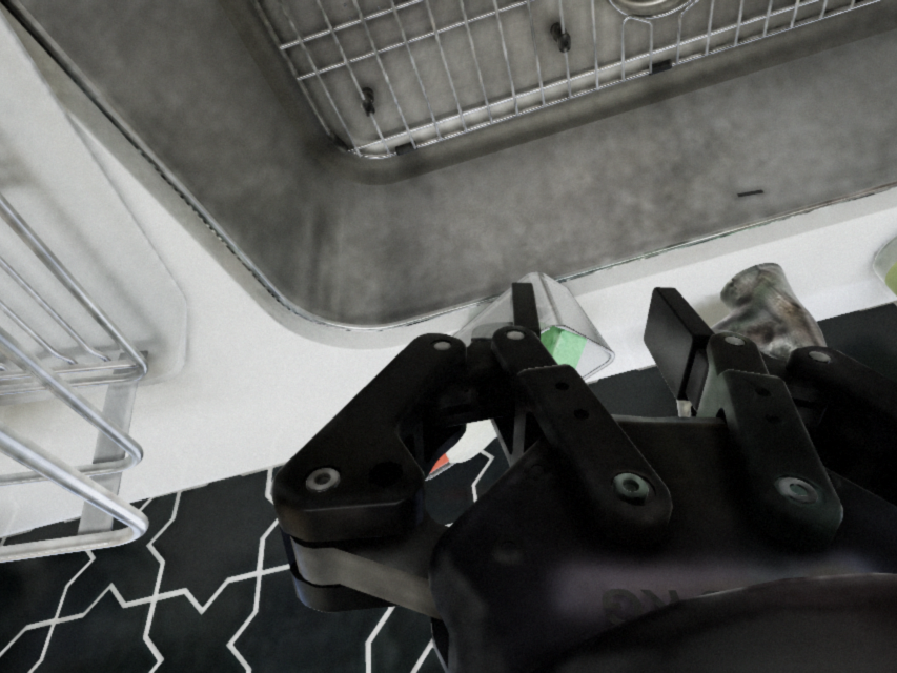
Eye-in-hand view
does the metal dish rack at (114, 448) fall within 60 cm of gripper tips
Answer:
yes
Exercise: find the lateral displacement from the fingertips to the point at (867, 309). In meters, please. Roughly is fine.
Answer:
0.32 m to the right
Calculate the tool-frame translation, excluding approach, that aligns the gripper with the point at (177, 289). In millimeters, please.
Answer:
232 mm to the left, 46 mm down
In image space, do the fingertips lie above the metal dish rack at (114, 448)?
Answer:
yes
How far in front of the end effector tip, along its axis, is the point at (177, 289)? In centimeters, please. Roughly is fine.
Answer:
12 cm
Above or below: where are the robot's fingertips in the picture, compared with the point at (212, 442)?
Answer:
above
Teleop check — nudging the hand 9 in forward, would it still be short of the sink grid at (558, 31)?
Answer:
yes
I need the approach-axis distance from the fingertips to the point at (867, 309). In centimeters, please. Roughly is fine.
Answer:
26 cm
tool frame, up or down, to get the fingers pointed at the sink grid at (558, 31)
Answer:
up
